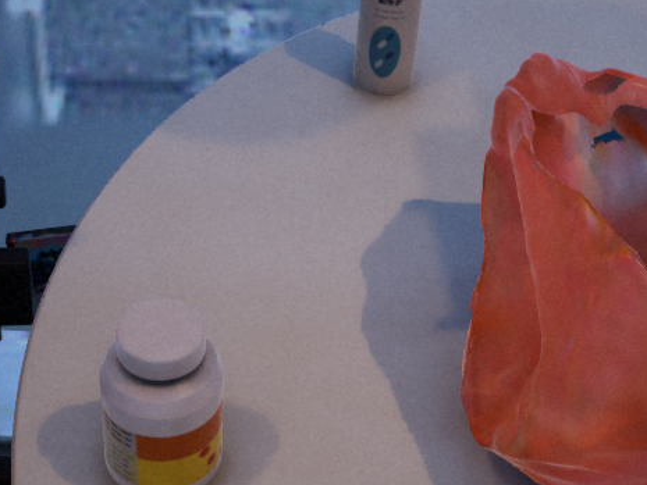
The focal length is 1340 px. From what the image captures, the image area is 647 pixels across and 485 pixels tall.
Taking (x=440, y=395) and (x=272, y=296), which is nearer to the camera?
(x=440, y=395)

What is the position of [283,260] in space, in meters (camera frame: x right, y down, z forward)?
(-0.024, 0.011, 0.788)

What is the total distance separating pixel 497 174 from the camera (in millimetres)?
674

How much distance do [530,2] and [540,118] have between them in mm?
347

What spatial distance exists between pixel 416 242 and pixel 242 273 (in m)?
0.109

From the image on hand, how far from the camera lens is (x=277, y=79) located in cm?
92.6

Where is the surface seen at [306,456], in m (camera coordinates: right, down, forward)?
(-0.008, 0.109, 0.678)

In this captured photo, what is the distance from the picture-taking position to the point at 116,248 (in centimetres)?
78.7

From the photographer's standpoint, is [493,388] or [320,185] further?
[320,185]

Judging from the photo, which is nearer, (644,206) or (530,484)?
(530,484)

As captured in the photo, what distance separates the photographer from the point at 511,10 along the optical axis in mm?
1014

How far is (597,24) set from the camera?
100.7 cm

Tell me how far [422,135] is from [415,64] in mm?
84

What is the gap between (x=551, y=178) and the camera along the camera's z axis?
606mm

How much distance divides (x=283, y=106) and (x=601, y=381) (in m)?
0.391

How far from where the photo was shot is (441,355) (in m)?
0.738

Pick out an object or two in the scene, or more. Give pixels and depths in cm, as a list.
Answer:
- short wide supplement bottle (187, 441): 62.3 cm

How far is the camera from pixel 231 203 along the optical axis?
2.702ft
